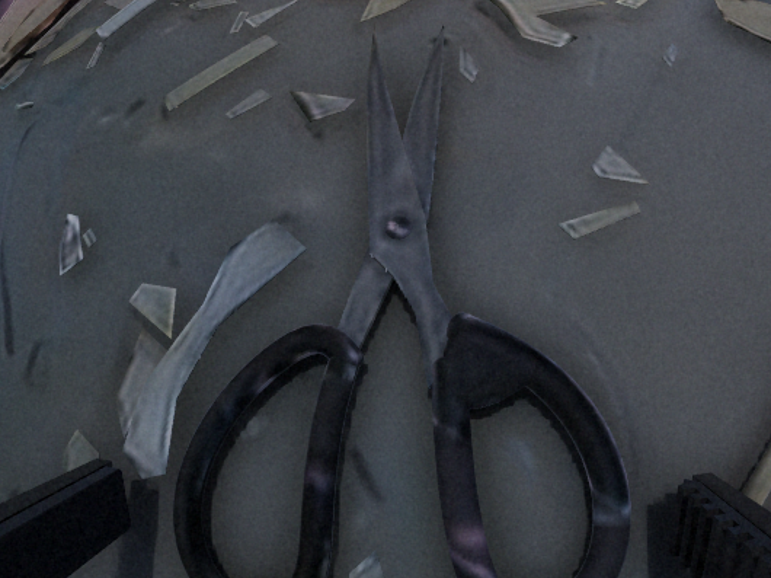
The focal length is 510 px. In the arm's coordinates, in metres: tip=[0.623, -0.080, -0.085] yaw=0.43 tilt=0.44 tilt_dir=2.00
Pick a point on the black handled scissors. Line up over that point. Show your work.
Black handled scissors: at (402, 200)
Where the gripper would land: (392, 525)
Error right in the picture ≈ 0.001 m
Error up in the picture ≈ 0.061 m
Picture right, in the arm's axes = (cos(yaw), sin(yaw)) = (cos(0.43), sin(0.43)) = (0.909, 0.417)
Picture up, in the arm's axes = (-sin(yaw), cos(yaw)) = (-0.417, 0.909)
Move = error right × picture right + error up × picture up = 0.001 × (0.909, 0.417) + 0.061 × (-0.417, 0.909) = (-0.025, 0.056) m
New position = tip + move = (0.623, -0.080) + (-0.025, 0.056) = (0.598, -0.024) m
Length of the move = √((-0.025)² + 0.056²) = 0.061 m
Lined up before the move (within 0.02 m)? 0.061 ≥ 0.02, so no
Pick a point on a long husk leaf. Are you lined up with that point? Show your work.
Long husk leaf: at (40, 6)
Where the gripper would land: (392, 525)
Error right in the picture ≈ -0.161 m
Error up in the picture ≈ 0.170 m
Picture right, in the arm's axes = (cos(yaw), sin(yaw)) = (cos(0.43), sin(0.43)) = (0.909, 0.417)
Picture up, in the arm's axes = (-sin(yaw), cos(yaw)) = (-0.417, 0.909)
Move = error right × picture right + error up × picture up = -0.161 × (0.909, 0.417) + 0.170 × (-0.417, 0.909) = (-0.217, 0.087) m
New position = tip + move = (0.623, -0.080) + (-0.217, 0.087) = (0.406, 0.007) m
Length of the move = √((-0.217)² + 0.087²) = 0.234 m
Lined up (within 0.02 m)? 0.234 ≥ 0.02, so no
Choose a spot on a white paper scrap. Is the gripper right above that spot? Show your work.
White paper scrap: at (232, 291)
Where the gripper would land: (392, 525)
Error right in the picture ≈ -0.033 m
Error up in the picture ≈ 0.041 m
Picture right, in the arm's axes = (cos(yaw), sin(yaw)) = (cos(0.43), sin(0.43)) = (0.909, 0.417)
Picture up, in the arm's axes = (-sin(yaw), cos(yaw)) = (-0.417, 0.909)
Move = error right × picture right + error up × picture up = -0.033 × (0.909, 0.417) + 0.041 × (-0.417, 0.909) = (-0.047, 0.024) m
New position = tip + move = (0.623, -0.080) + (-0.047, 0.024) = (0.576, -0.056) m
Length of the move = √((-0.047)² + 0.024²) = 0.053 m
Lined up (within 0.02 m)? 0.053 ≥ 0.02, so no
